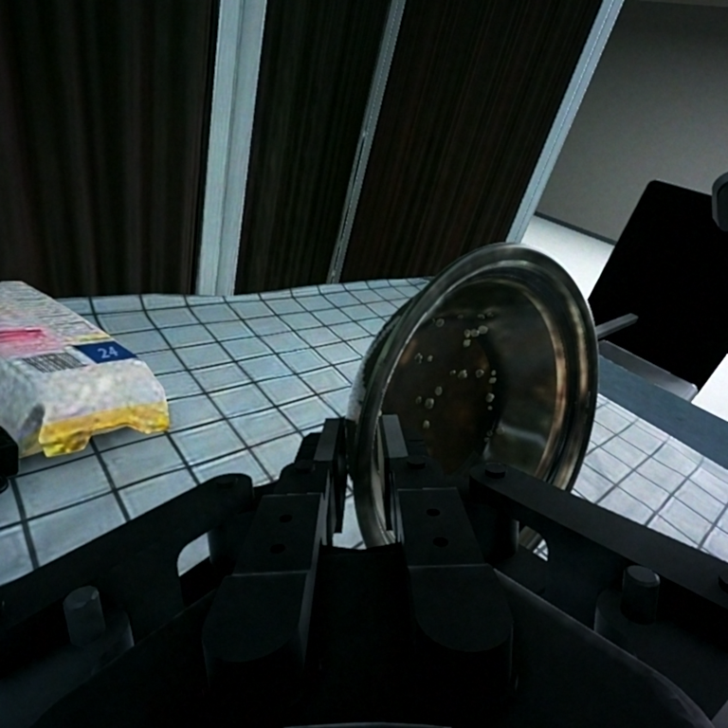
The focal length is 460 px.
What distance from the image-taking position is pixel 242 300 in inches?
22.11

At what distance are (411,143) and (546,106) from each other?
1.097 ft

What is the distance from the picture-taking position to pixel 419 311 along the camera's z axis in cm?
13.3

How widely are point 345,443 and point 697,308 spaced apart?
1507 millimetres

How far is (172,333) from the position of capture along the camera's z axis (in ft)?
1.528

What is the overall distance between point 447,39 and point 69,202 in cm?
77.6

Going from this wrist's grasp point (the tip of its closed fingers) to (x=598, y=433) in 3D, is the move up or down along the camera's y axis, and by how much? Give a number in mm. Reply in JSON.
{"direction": "down", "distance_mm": 48}

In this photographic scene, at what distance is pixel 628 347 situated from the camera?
1.448 m

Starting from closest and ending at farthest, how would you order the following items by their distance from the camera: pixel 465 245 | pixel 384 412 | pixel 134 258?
pixel 384 412 < pixel 134 258 < pixel 465 245

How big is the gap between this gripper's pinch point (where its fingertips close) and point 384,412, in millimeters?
28

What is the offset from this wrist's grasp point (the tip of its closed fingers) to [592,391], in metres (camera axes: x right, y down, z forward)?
(0.102, -0.017, 0.049)

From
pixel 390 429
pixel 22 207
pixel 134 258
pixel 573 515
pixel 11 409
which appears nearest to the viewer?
pixel 573 515

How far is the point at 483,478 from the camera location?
0.350ft

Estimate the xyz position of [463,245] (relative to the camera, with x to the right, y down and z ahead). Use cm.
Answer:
(25.1, -30.1, 115.7)

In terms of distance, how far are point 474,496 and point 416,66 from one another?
0.999 m

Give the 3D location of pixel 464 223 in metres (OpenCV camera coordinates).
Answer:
(0.248, -0.346, 1.125)

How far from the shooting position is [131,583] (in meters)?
0.084

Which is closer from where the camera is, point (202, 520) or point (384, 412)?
point (202, 520)

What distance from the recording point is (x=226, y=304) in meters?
0.543

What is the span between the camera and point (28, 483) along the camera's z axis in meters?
0.283

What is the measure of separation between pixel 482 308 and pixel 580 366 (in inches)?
2.12

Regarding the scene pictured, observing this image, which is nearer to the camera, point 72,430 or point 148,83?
point 72,430

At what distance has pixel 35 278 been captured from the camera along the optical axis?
48.5 cm

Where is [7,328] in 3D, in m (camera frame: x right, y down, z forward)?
(-0.249, -0.025, 0.320)

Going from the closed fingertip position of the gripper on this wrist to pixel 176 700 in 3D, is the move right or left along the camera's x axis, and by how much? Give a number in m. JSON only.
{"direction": "left", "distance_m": 0.023}

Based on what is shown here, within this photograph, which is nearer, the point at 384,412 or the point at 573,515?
the point at 573,515

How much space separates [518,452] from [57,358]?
0.975 feet
